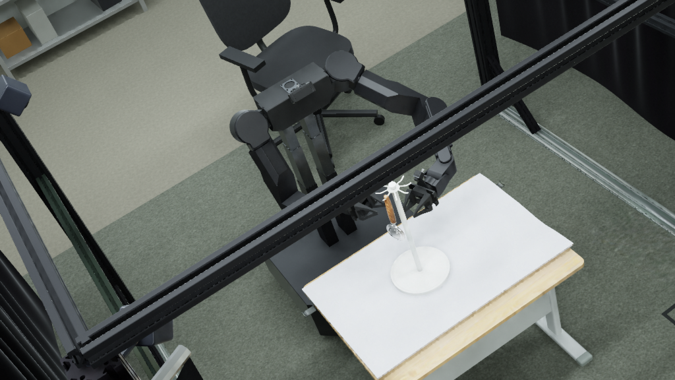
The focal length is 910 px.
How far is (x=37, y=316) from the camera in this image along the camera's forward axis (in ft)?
13.431

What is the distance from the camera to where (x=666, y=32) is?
3.078 m

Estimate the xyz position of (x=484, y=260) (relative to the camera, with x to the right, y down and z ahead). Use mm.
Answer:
(502, 240, 3111)

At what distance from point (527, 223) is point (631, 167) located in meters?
1.105

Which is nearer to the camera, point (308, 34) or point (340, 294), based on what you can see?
point (340, 294)

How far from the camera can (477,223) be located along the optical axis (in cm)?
323.8

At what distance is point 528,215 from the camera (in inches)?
126.02

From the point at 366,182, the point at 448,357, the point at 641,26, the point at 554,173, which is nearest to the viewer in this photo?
the point at 366,182

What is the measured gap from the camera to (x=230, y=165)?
480.8 cm

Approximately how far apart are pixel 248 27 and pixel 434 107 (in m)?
1.575

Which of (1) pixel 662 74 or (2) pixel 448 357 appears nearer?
(2) pixel 448 357

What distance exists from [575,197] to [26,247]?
2918 mm

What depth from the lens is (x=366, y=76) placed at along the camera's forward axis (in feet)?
10.697

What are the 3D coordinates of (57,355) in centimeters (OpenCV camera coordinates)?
(-125.0, 73.8, 405.9)

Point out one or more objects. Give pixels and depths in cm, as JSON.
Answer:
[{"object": "round-headed utensil", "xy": [391, 231], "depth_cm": 295.9}, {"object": "white utensil stand", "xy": [414, 270], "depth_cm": 314.9}]

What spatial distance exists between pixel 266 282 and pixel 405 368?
135.5 centimetres

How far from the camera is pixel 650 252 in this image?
3.694m

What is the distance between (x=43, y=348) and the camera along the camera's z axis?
12.757ft
